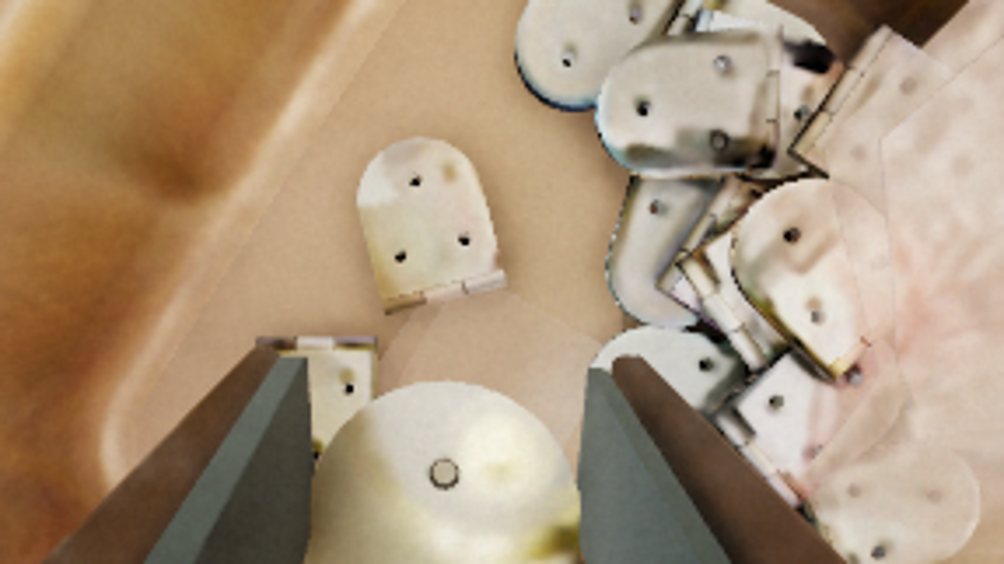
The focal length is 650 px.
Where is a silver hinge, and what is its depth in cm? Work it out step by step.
Pixel: (676, 71)
Edges: (595, 110), (779, 96)
Size in the image = √((779 - 595)² + (110 - 96)²) = 185 px
True size ≈ 4.3 cm
Distance = focal length × true size / size in the image = 650 × 4.3 / 185 = 15.1 cm
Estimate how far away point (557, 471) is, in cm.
7.7
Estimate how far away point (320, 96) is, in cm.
17.5
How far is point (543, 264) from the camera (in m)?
0.18
